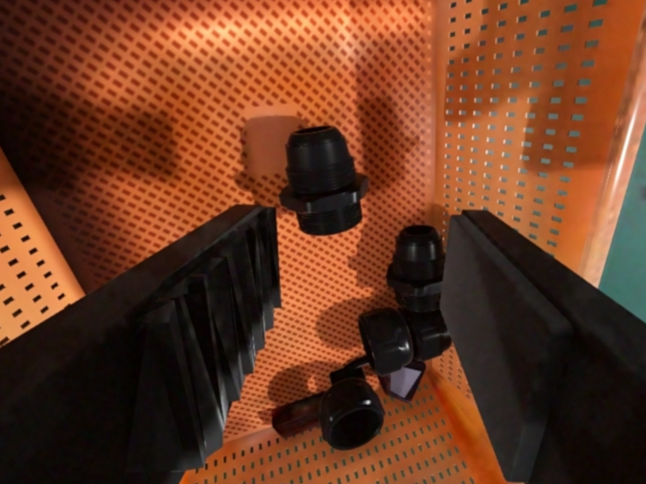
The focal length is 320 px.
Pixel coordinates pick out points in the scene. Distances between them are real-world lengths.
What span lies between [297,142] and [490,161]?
0.093 m

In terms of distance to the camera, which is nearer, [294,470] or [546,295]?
[546,295]

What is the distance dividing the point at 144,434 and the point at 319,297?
167 millimetres

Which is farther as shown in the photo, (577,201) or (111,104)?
(111,104)

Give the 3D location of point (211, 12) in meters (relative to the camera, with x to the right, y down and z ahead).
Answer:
(-0.043, -0.094, 0.138)

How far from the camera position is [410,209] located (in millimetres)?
191

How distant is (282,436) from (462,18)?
0.889 ft

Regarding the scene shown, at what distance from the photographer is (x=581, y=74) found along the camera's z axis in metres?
0.099

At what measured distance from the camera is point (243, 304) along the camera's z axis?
62 mm

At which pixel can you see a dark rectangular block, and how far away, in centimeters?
(294, 423), 22.6 centimeters

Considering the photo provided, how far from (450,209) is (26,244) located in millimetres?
200

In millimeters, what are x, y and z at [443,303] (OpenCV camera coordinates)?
(32, 16, 79)

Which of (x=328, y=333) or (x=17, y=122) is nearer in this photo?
(x=17, y=122)

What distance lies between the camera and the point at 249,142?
160 mm

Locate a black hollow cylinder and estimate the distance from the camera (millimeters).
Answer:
(355,421), 221 millimeters

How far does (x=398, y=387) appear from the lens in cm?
21.8

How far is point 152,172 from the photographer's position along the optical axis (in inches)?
6.27

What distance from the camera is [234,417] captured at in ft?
0.761

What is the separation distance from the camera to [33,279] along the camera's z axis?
154mm
